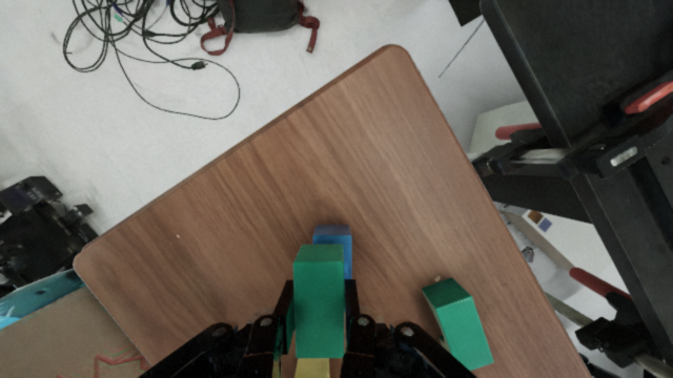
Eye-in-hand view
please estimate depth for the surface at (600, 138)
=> approx. 17.3 cm
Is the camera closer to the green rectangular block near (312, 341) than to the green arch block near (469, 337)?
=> yes
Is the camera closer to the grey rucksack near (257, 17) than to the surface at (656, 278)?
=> no
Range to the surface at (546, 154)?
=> approx. 20.7 cm
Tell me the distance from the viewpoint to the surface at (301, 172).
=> approx. 18.9 cm
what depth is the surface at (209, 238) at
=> approx. 19.5 cm
